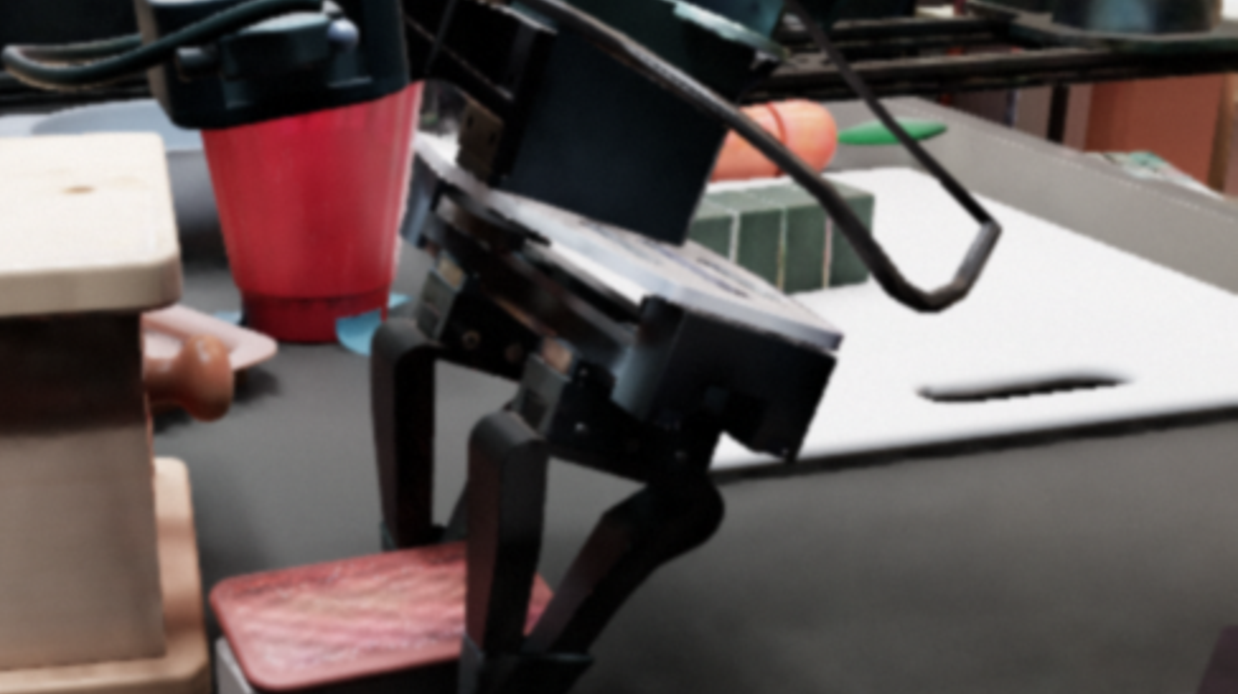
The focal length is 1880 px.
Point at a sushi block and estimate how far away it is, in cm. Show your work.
Position in the image: (809, 270)
Edge pixels: (777, 185), (818, 289)
Size in pixels = √((818 - 777)² + (289 - 185)²) = 112 px
True size ≈ 4.6 cm
Depth = focal length × true size / size in pixels = 1880 × 4.6 / 112 = 77.2 cm
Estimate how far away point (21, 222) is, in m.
0.44
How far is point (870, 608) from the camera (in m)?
0.50
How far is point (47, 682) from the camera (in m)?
0.44
